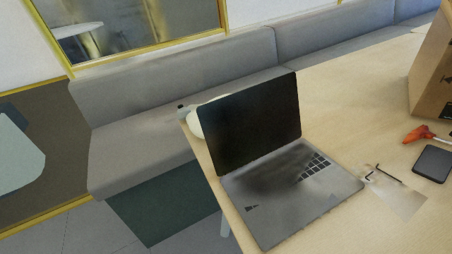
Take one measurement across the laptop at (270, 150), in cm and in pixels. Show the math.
Actual size: about 33.3 cm
Opposite edges: (235, 92), (314, 220)
Size in pixels = sqrt((314 - 235)^2 + (220 - 92)^2) = 150 px
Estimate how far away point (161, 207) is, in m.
1.296
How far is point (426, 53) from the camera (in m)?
0.682
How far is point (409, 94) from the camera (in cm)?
73.1
